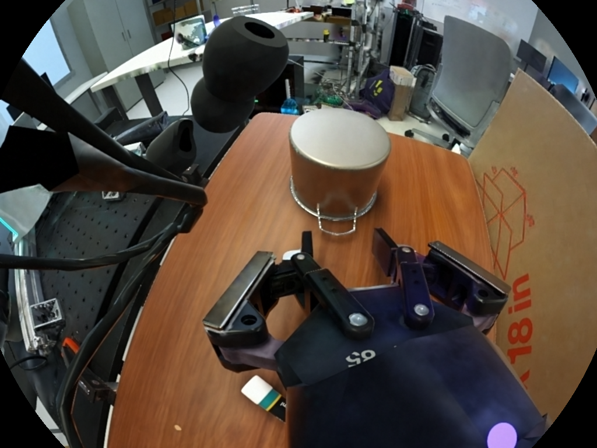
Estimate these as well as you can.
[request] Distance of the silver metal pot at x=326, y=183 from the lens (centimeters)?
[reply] 17.3 cm
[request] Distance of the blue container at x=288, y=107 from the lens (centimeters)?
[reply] 135.5 cm
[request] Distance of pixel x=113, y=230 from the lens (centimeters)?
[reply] 22.3 cm
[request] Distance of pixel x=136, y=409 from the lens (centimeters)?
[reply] 11.3 cm
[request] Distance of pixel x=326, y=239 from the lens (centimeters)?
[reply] 20.3 cm
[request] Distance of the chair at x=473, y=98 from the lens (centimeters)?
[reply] 74.6 cm
